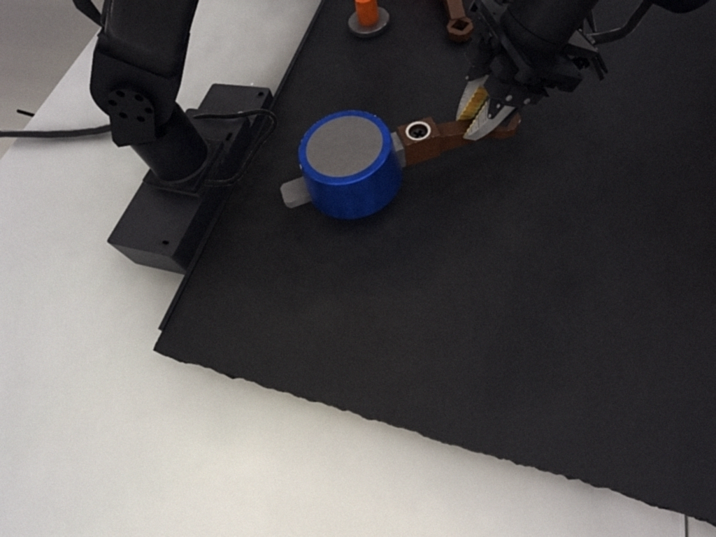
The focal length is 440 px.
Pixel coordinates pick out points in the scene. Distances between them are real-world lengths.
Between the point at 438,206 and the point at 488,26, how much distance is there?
0.165 meters

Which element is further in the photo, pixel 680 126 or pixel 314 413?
pixel 680 126

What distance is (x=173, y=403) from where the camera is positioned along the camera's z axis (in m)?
0.427

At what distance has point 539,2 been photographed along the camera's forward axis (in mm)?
327

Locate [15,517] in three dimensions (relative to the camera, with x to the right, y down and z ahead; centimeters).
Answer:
(-31.3, 22.7, 40.3)

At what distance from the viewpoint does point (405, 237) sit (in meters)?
0.445

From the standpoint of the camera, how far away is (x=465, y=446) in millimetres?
350

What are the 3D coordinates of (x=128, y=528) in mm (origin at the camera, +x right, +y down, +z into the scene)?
(-199, 226, 383)

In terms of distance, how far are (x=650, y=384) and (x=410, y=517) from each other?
0.711 ft

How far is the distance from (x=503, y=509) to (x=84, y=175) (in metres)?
0.626

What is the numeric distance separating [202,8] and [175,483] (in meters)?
0.712

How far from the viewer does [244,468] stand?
389 mm

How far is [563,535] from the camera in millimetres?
330

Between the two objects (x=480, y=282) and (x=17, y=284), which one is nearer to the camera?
(x=480, y=282)

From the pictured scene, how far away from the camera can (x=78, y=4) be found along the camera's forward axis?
0.429m

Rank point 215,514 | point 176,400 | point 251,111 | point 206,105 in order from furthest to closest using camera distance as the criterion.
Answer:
point 206,105 → point 251,111 → point 176,400 → point 215,514

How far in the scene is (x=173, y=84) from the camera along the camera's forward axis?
1.172ft
